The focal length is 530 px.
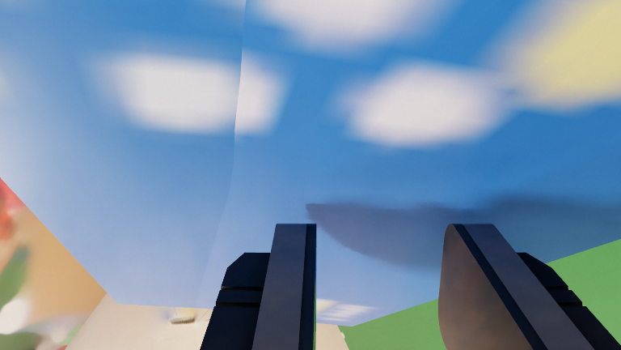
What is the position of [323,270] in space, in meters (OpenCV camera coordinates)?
(0.003, 0.025, 0.142)

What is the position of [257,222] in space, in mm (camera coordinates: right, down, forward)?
(-11, 10, 109)

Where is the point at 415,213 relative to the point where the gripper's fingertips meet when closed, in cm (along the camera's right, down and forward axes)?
(0.7, -1.3, 0.8)

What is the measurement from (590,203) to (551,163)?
18mm

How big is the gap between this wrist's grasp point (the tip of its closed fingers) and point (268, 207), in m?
0.027

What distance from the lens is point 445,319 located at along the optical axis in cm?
9.2

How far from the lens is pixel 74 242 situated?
12.6 centimetres

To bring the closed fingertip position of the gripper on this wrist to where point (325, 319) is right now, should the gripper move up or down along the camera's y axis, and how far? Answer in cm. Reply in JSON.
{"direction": "down", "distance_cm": 4.1}

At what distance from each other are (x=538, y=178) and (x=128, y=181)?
0.064m

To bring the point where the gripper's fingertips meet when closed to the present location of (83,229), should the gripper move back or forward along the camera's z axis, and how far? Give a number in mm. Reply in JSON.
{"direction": "forward", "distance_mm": 27}

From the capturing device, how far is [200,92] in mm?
62

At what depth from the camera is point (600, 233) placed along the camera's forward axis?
0.098 metres

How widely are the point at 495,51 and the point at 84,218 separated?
3.42 inches

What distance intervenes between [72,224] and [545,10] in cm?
9.9

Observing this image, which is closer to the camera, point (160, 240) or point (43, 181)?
point (43, 181)

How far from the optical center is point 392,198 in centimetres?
9.0

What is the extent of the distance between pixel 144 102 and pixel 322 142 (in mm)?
24

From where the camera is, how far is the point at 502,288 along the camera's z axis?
0.069m

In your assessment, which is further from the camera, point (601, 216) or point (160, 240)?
point (160, 240)

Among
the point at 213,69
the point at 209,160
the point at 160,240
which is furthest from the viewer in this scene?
the point at 160,240

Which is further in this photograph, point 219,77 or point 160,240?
point 160,240

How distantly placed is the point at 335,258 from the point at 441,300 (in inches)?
1.55

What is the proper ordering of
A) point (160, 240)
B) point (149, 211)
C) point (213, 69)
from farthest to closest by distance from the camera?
point (160, 240), point (149, 211), point (213, 69)

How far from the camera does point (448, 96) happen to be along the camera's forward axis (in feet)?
0.196

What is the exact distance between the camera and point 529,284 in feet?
0.229

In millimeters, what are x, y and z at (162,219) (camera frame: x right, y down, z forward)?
(-30, 9, 109)

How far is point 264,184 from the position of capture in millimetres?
89
